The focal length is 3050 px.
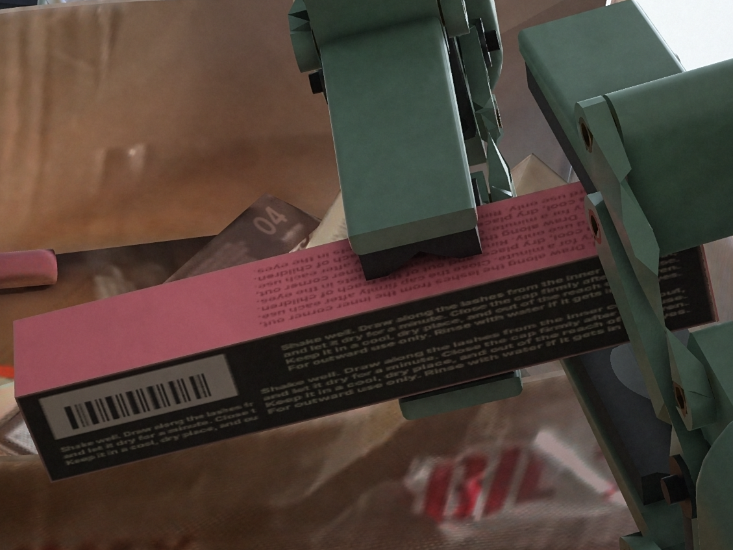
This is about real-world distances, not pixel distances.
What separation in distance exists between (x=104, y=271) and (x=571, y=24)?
410 mm

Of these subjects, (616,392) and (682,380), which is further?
(616,392)

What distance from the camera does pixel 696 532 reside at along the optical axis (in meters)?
0.508

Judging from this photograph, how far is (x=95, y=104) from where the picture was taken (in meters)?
0.909

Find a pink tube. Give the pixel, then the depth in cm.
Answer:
[37, 262], 91.3 cm

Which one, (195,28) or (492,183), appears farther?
(195,28)

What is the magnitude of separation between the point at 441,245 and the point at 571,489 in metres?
0.316

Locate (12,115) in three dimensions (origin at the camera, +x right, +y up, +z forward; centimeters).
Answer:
(-10.5, 4.7, 90.5)

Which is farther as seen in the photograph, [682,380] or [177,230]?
[177,230]

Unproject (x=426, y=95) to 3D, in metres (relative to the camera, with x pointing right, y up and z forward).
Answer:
(0.011, 0.033, 0.554)

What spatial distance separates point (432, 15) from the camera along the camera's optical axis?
0.568 metres

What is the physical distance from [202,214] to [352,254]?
412mm

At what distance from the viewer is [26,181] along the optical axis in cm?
92.3

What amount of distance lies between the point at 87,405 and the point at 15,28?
0.364 metres

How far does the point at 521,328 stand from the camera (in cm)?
54.2

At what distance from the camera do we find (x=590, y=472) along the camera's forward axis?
841 mm

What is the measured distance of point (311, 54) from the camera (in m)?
0.572

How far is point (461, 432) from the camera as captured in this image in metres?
0.805
